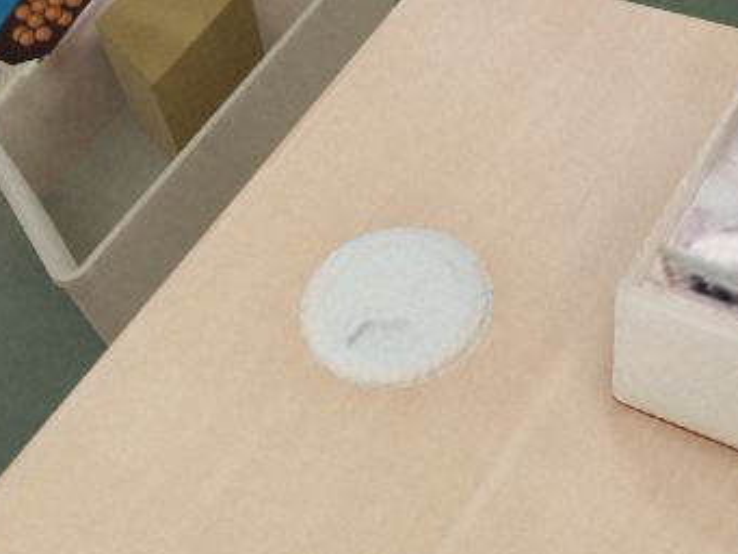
pixel x=509, y=451/pixel x=301, y=146 closer to camera: Pixel x=509, y=451
pixel x=20, y=535 distance from the white round disc @ x=392, y=325: 161 millimetres
depth reading for the white round disc @ x=392, y=325: 573 millimetres
Distance (pixel x=509, y=451, pixel x=436, y=319): 64 millimetres
